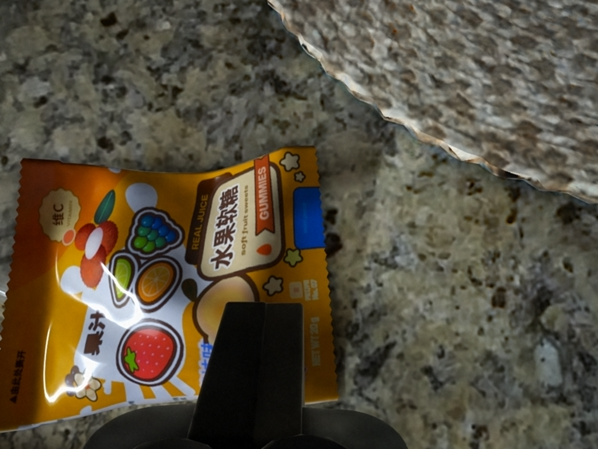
distance camera to the point at column 306, row 111 (meters):
0.209
viewer distance to the point at column 301, row 349 (meters):
0.071
camera depth of the point at column 118, row 139 (meters):
0.206
the point at column 50, row 389 observed depth (meters):
0.165
the point at column 145, row 34-the point at column 561, row 335 closer to camera:
point at column 561, row 335
est. distance the point at column 145, row 34 to the point at column 118, row 139 (meters):
0.052
depth reading for the point at column 379, row 163 (meters):
0.201
direct distance the point at column 306, row 111–the point at column 301, row 349 (meters):
0.153
